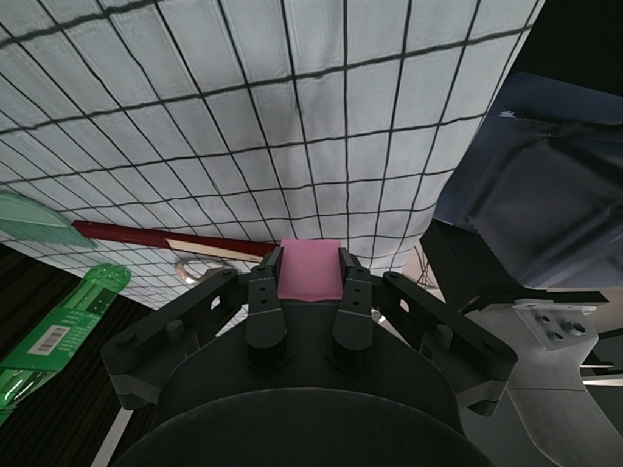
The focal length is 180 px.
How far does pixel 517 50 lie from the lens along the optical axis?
0.13 metres

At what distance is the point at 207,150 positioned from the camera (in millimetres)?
181

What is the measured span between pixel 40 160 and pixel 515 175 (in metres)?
0.65

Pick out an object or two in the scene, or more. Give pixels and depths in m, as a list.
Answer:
- round metal dish (196,281): 0.404 m
- green plastic bottle (64,326): 0.290 m
- green brush (45,224): 0.274 m

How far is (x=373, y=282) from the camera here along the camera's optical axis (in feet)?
0.35

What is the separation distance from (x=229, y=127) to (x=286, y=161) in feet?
0.19

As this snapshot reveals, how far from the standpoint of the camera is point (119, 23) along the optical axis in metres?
0.12

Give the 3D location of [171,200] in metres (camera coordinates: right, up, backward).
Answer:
(-0.178, 0.042, -0.234)

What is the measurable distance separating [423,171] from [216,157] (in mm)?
209

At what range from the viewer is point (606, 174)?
21.6 cm

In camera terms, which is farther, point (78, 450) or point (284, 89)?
point (78, 450)

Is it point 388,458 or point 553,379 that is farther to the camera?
point 553,379

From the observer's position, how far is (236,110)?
15.6 centimetres

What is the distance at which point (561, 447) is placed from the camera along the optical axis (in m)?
0.29

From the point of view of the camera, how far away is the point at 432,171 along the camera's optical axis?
0.606 ft

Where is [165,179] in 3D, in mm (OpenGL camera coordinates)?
(-168, 62, -211)

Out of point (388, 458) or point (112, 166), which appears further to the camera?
point (112, 166)

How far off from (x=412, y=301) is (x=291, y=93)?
162 mm
